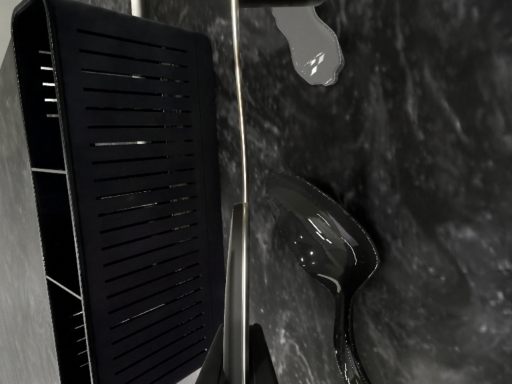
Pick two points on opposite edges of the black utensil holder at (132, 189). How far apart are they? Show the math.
True size: about 12.3 cm
Edges: (33, 195), (219, 184)
Size in pixels = sqrt((219 - 33)^2 + (195 - 184)^2) = 186 px
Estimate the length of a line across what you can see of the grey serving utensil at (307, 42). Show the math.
True size: about 2.6 cm
Edges: (290, 50), (334, 32)
Size in pixels = sqrt((334 - 290)^2 + (50 - 32)^2) = 48 px
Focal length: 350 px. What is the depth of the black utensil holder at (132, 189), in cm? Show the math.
Distance from the camera = focal length * true size / size in pixels = 350 * 12.3 / 186 = 23.1 cm
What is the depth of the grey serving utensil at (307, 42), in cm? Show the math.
Distance from the camera = focal length * true size / size in pixels = 350 * 2.6 / 48 = 19.0 cm
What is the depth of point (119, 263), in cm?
21.4
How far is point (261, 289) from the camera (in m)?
0.26
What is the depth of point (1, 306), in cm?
100.7
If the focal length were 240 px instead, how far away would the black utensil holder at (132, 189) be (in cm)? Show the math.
Distance from the camera = focal length * true size / size in pixels = 240 * 12.3 / 186 = 15.9 cm
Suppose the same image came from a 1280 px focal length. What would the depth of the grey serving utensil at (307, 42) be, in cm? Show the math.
Distance from the camera = focal length * true size / size in pixels = 1280 * 2.6 / 48 = 69.3 cm
